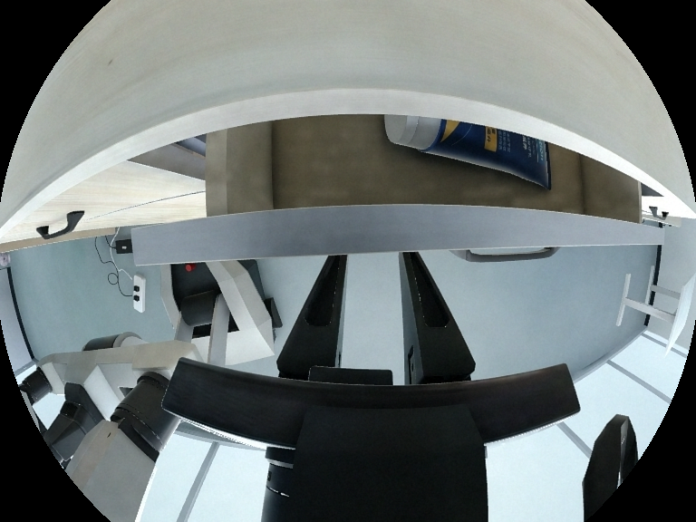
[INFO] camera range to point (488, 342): 47.3 inches
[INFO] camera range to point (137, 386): 8.0 inches
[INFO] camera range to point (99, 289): 40.4 inches
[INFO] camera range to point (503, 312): 46.2 inches
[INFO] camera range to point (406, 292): 3.8 inches
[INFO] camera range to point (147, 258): 3.3 inches
